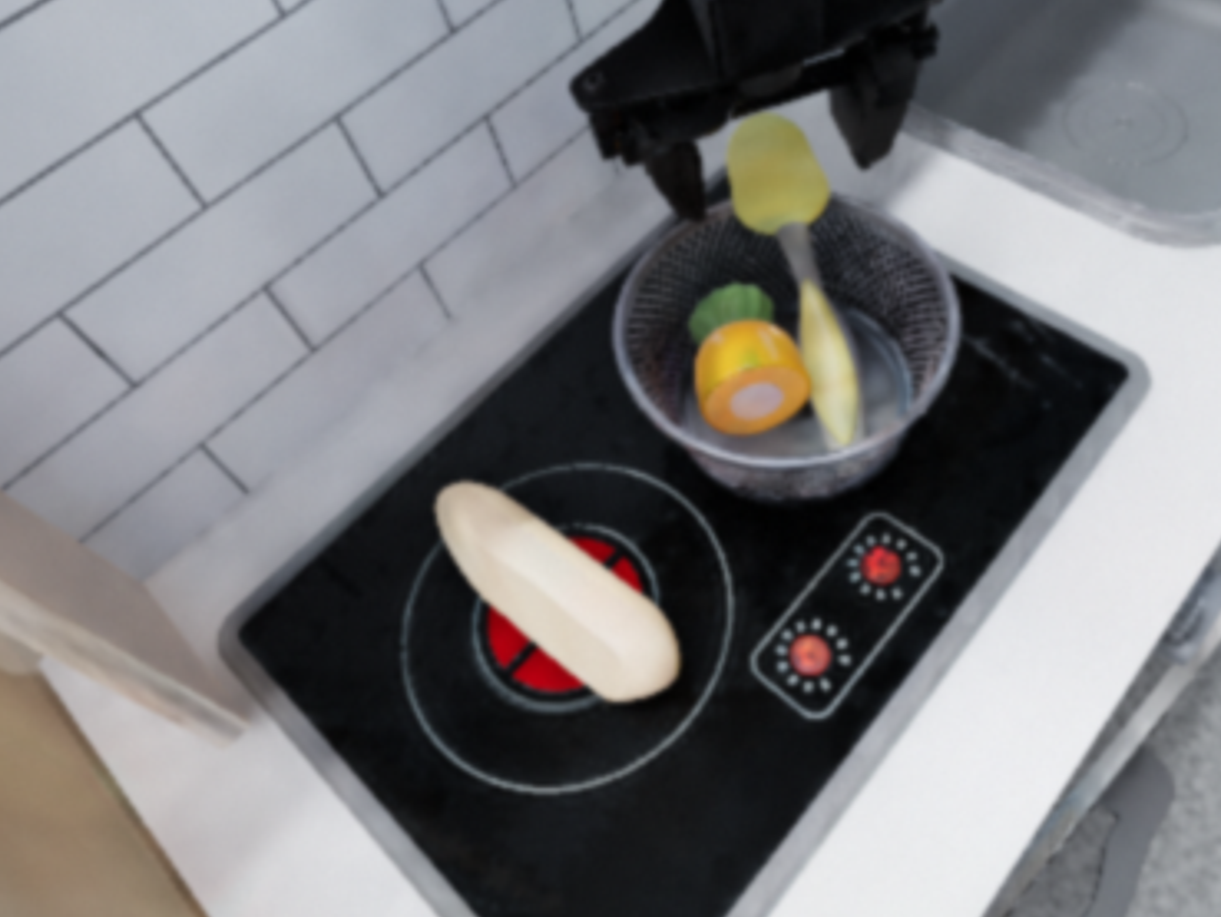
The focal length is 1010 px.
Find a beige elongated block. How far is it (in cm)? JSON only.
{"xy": [636, 653], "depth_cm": 28.4}
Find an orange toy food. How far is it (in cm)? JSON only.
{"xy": [749, 349], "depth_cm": 33.2}
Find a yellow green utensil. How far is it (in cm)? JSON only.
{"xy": [779, 180], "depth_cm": 33.5}
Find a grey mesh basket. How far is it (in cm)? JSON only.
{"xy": [799, 445], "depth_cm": 35.0}
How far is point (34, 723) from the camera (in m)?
0.310
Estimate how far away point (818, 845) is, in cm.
28.0
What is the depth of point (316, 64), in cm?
31.1
